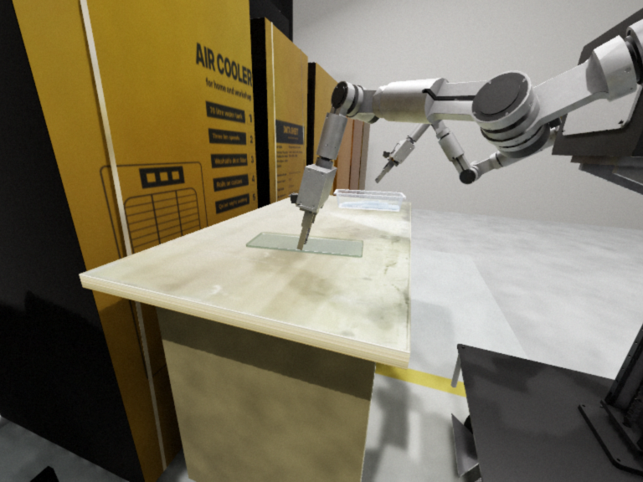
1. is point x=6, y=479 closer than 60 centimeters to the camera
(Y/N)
N.
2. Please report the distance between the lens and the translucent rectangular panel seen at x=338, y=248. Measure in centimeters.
65.7 centimeters.
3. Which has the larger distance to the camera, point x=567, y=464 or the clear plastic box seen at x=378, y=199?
The clear plastic box seen at x=378, y=199.
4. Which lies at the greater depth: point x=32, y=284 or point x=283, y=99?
Point x=283, y=99.
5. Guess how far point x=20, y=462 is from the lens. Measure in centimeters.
86.5 centimeters.
